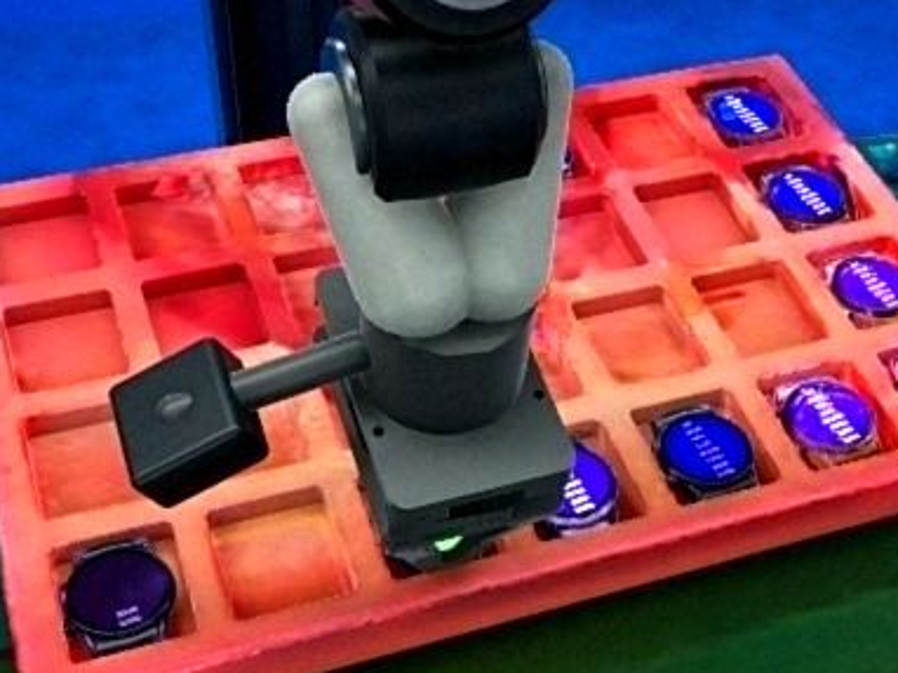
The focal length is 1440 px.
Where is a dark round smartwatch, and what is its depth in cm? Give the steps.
Position in the image: (95, 603)
Endpoints: (63, 610), (175, 582)
Size in the image = √((175 − 63)² + (610 − 582)²) = 115 px
Physical size ≈ 4.2 cm
Distance from the camera = focal length × physical size ÷ size in the image = 1440 × 4.2 ÷ 115 = 52.6 cm
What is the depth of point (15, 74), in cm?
201.7
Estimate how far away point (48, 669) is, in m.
0.518
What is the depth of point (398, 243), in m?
0.421
